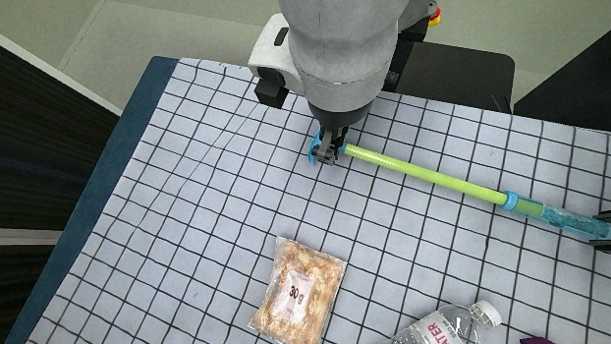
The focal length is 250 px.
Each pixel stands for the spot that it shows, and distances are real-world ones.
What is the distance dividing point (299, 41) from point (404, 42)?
42.4cm

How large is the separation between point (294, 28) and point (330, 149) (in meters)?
0.17

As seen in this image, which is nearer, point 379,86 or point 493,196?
point 379,86

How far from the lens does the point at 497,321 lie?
1.083 ft

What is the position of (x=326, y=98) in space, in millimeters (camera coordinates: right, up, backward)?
(18, 64, -220)

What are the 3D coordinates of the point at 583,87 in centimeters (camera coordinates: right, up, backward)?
(57.8, 17.5, -52.7)

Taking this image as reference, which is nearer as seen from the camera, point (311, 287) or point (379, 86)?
point (379, 86)

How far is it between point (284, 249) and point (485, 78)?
108.8cm

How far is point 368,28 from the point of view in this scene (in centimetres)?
14.8

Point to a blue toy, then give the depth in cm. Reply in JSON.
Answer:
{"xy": [550, 218], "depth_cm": 35.6}

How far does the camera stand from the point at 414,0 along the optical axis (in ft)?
1.47

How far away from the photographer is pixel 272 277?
380 mm

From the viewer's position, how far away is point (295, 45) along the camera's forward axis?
7.47 inches

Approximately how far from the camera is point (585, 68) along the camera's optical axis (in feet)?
1.76

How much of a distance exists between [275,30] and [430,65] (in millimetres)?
1027

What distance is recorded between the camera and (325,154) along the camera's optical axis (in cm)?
30.1

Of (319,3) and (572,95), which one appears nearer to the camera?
(319,3)

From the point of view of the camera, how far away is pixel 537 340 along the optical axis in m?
0.34
